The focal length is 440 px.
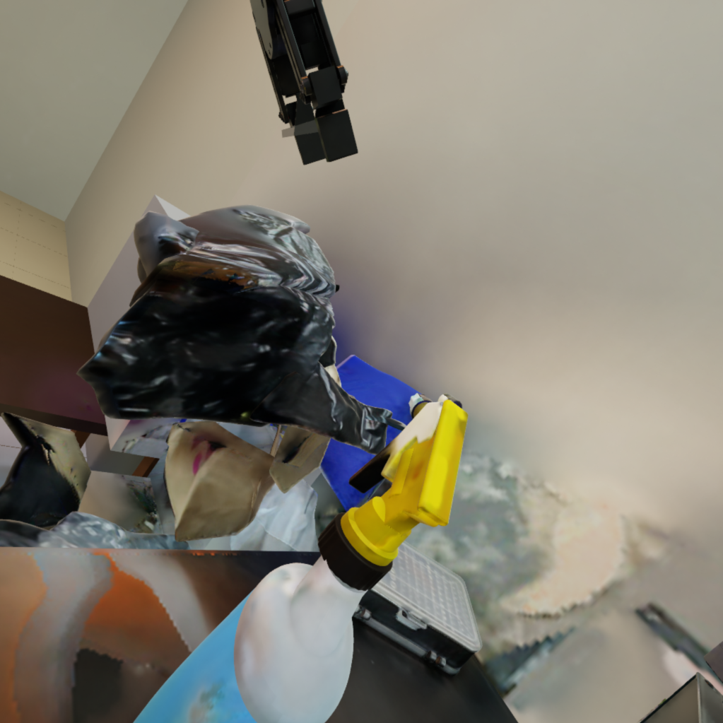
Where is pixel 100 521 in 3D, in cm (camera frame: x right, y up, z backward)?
(-32.3, -19.8, -54.6)

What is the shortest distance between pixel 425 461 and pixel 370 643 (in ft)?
0.91

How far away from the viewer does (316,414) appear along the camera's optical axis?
373mm

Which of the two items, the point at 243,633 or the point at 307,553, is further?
the point at 307,553

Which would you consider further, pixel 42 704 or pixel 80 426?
pixel 80 426

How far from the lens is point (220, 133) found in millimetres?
1492

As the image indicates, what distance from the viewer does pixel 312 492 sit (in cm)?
63.5

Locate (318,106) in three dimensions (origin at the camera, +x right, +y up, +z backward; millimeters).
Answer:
(-19, 111, -193)

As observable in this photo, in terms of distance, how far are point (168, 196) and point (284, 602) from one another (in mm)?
1743

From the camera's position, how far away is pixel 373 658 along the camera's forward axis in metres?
0.38

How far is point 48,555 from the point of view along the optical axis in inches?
10.90

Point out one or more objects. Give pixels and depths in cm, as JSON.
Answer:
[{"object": "brown cardboard", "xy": [210, 467], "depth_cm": 50.4}, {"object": "black plastic bag", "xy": [241, 336], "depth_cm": 36.8}]

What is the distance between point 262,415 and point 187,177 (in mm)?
1479

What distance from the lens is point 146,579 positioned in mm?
306

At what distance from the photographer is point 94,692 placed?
0.23m

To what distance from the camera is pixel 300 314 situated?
36.6 centimetres

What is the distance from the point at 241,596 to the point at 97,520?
306mm

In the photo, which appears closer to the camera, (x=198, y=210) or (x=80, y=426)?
(x=80, y=426)
